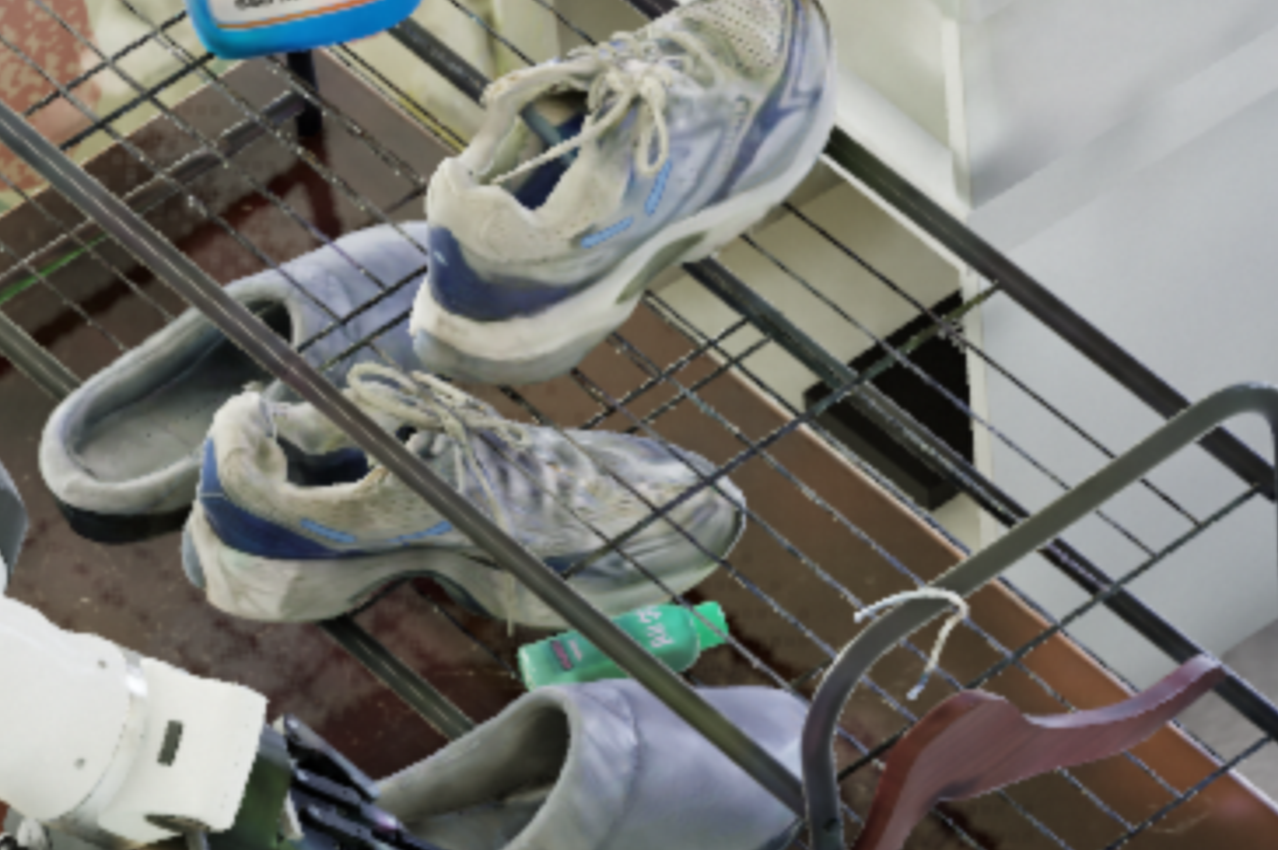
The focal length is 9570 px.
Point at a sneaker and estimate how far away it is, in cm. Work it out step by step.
Pixel: (565, 145)
Endpoints: (532, 67), (683, 261)
Size in the image = √((683 - 532)² + (261 - 67)²) = 246 px
Real size ≈ 12.2 cm
Depth = focal length · real size / size in the image = 9570 · 12.2 / 246 = 474.6 cm
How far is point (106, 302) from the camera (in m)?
5.05
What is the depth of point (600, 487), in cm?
465.2
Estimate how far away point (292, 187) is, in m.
5.10
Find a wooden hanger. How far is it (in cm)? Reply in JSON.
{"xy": [943, 757], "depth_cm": 436.0}
